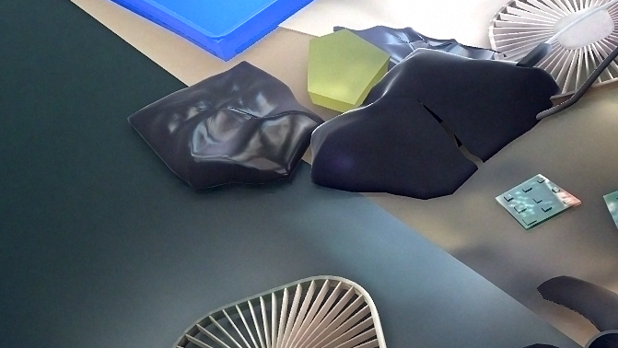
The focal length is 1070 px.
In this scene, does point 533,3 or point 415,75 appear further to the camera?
point 533,3

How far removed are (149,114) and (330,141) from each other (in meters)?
0.209

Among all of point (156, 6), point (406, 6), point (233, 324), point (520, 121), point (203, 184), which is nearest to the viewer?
point (233, 324)

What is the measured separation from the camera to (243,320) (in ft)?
2.456

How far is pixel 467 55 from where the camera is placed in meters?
0.895

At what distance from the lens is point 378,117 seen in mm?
849

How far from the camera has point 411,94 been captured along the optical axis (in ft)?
2.781

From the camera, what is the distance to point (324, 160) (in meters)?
0.839

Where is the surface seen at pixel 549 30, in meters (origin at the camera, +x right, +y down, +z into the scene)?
(0.200, -0.119, 0.893)

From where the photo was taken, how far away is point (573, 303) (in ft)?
2.186

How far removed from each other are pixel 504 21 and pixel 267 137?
230mm

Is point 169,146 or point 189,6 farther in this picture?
point 189,6

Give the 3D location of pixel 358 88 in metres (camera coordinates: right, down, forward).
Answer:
(0.042, -0.072, 0.907)

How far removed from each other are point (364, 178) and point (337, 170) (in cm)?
2.3

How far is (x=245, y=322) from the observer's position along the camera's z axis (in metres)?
0.747

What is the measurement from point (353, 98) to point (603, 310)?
1.039ft

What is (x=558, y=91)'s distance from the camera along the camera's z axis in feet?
2.748
